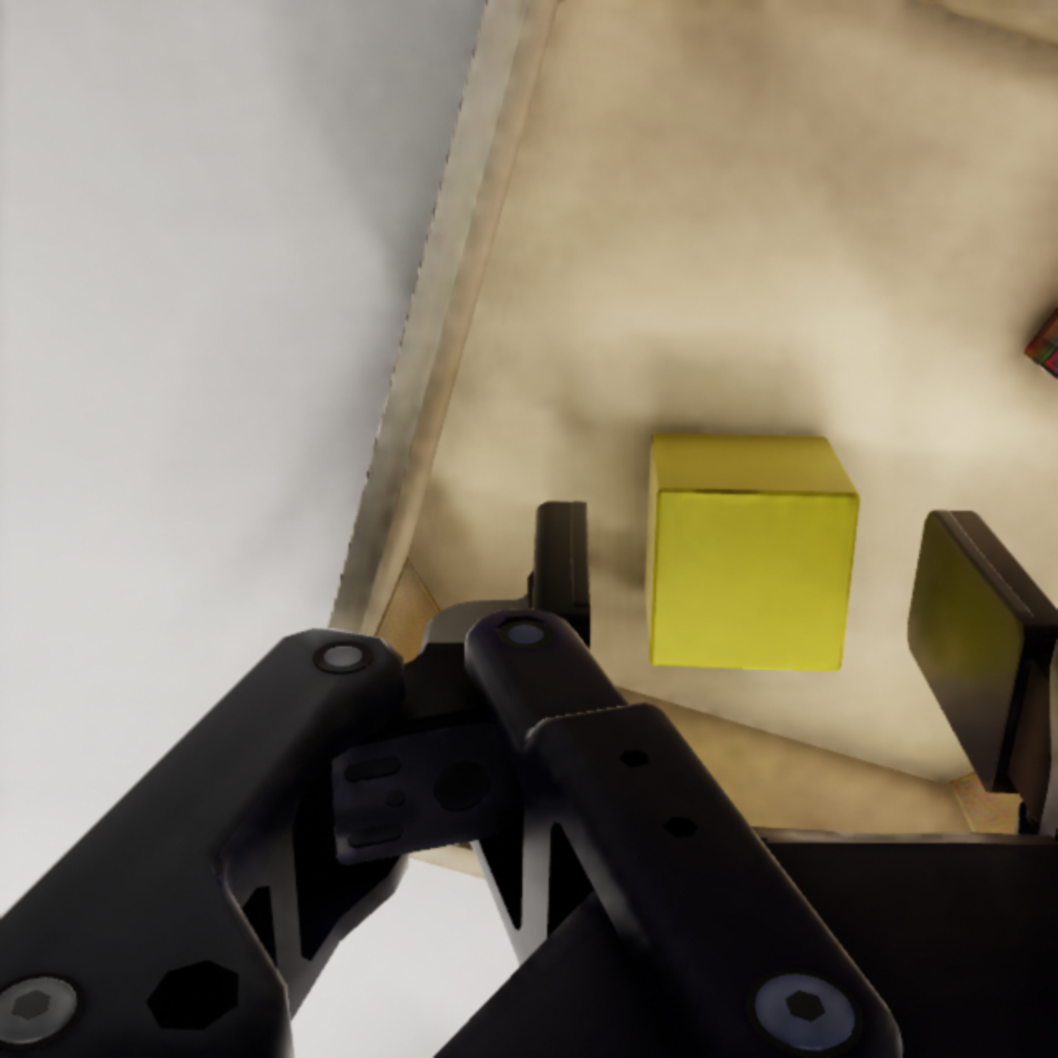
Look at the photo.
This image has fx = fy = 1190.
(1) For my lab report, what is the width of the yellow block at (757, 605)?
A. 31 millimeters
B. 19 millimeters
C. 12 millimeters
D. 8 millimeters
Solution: A. 31 millimeters
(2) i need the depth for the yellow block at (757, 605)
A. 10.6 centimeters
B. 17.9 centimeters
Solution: B. 17.9 centimeters
